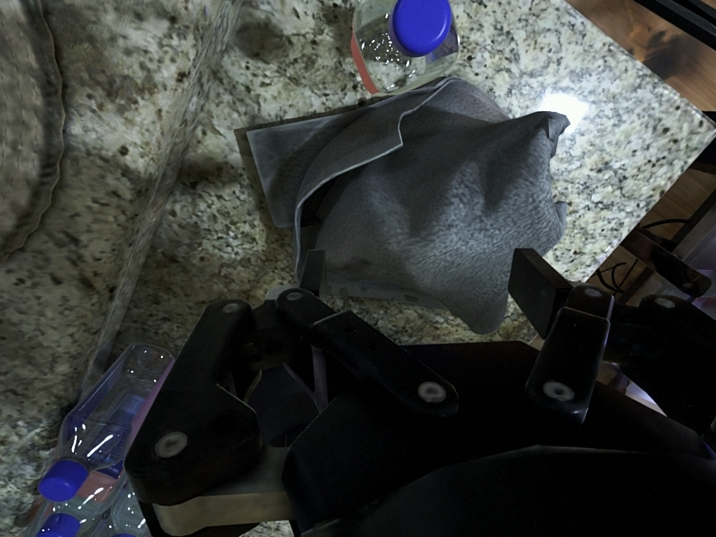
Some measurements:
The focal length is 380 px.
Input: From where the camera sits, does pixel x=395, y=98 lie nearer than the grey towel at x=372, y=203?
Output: No
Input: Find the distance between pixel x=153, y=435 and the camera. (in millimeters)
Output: ~71 mm
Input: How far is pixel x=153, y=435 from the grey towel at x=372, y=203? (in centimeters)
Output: ~22.6 cm
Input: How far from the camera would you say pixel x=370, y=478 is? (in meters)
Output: ~0.065 m
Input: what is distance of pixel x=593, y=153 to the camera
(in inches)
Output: ~15.6 in
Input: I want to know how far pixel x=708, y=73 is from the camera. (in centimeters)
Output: ~114.7 cm
